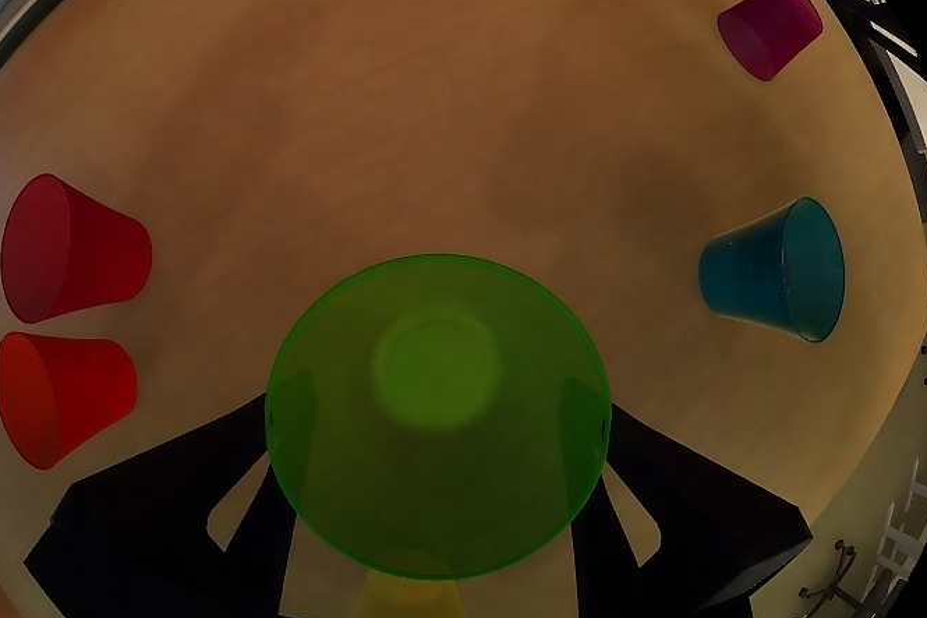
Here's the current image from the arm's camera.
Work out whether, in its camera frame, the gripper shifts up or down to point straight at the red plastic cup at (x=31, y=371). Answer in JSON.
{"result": "down"}
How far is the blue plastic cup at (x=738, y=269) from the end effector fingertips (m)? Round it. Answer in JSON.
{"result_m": 0.18}
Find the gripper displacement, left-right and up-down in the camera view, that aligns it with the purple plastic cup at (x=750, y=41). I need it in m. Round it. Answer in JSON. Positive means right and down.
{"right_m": 0.26, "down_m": -0.18}
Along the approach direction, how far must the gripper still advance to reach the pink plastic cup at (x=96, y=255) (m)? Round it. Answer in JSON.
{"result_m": 0.05}
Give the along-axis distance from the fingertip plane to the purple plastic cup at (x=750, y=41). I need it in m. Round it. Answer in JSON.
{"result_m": 0.20}
